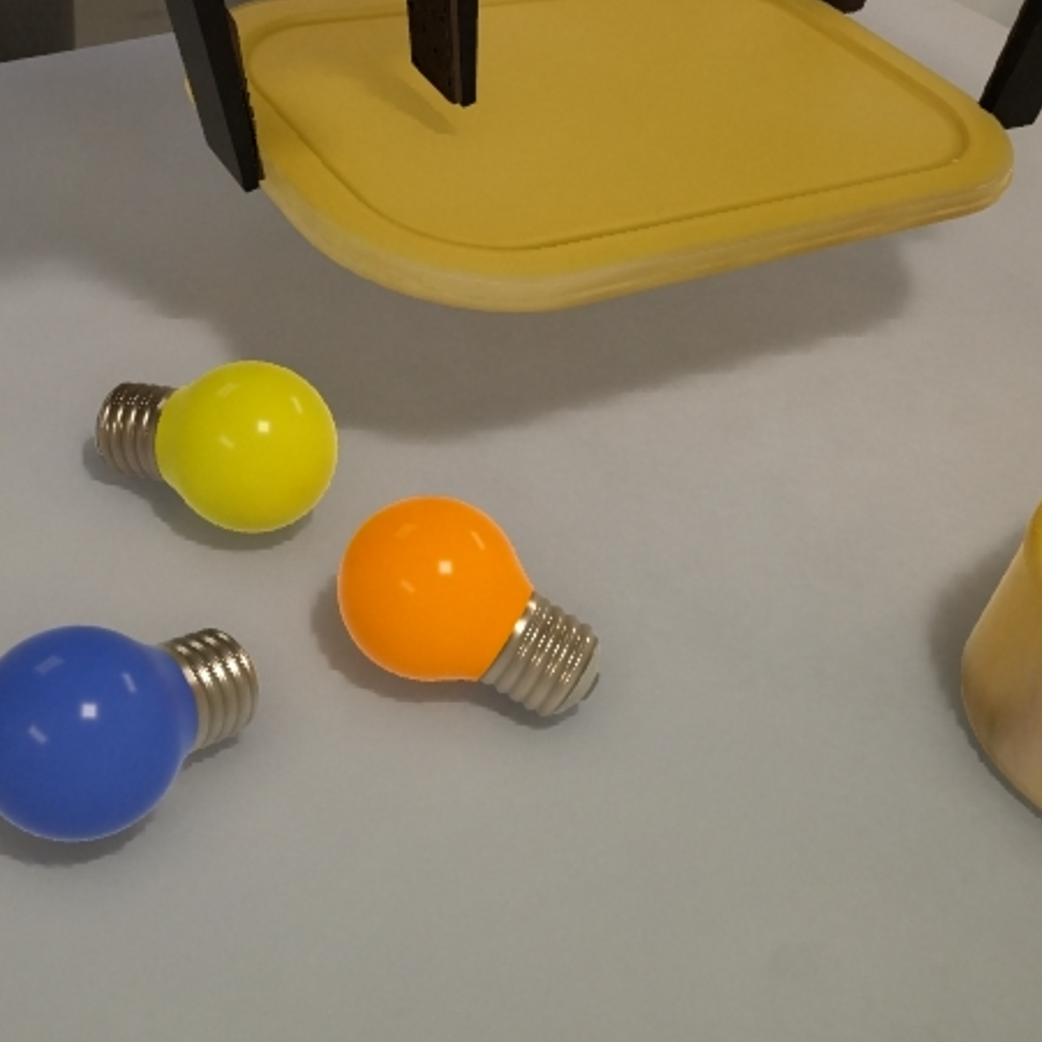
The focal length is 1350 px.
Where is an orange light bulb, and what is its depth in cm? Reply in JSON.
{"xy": [442, 608], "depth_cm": 29.8}
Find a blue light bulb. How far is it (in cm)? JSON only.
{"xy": [35, 758], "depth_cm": 25.4}
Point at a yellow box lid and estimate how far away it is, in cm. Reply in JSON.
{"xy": [613, 142], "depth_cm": 38.8}
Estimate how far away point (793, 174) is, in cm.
39.0
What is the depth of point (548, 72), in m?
0.415
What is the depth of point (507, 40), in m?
0.427
